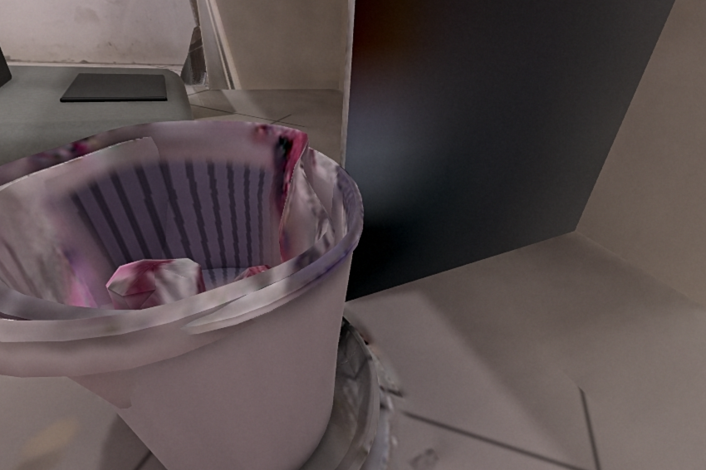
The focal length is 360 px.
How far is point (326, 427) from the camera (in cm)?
37.3
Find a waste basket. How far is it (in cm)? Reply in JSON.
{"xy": [201, 252], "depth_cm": 38.3}
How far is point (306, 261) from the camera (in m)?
0.216
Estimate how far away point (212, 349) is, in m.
0.184
